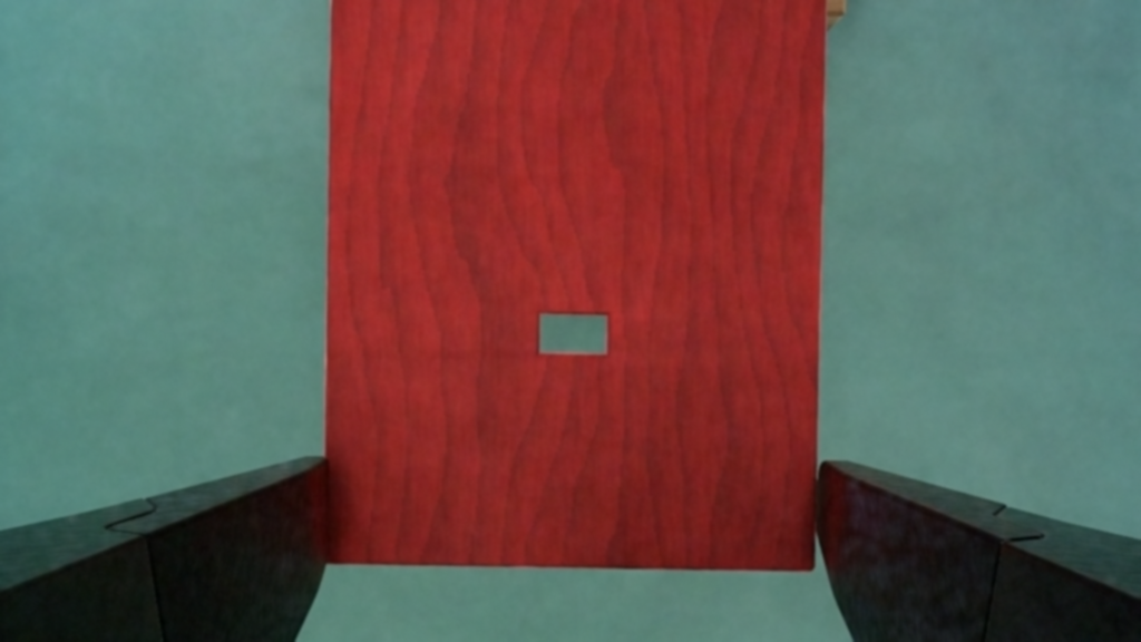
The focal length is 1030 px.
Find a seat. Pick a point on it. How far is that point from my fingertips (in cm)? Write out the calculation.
Where the fingertips would meet: at (570, 476), depth ≈ 14.9 cm
Seat: at (683, 214), depth ≈ 14.3 cm
Ahead = object depth − fingertip depth = 14.3 − 14.9 = -0.6 cm
Right of the fingertips ≈ 1.6 cm
Down from the fingertips ≈ -3.7 cm
Straight-line distance = √(ahead² + right² + down²) = √((-0.6)² + 1.6² + (-3.7)²) = 4.1 cm
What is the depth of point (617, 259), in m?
0.143
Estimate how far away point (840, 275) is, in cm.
26.4
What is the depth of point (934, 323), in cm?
26.4
